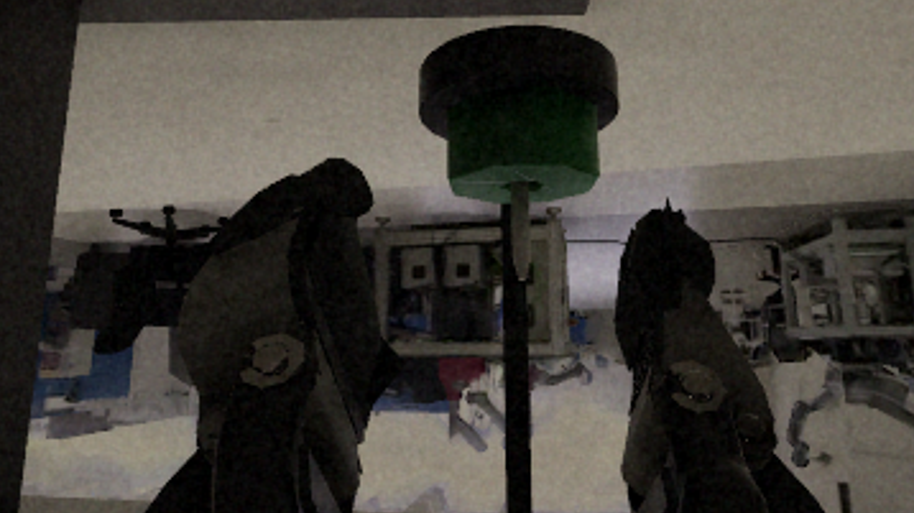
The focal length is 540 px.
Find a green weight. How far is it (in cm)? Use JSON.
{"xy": [562, 126], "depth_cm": 13.3}
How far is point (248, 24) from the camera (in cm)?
24.5
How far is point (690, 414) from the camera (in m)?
0.08
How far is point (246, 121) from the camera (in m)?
0.36
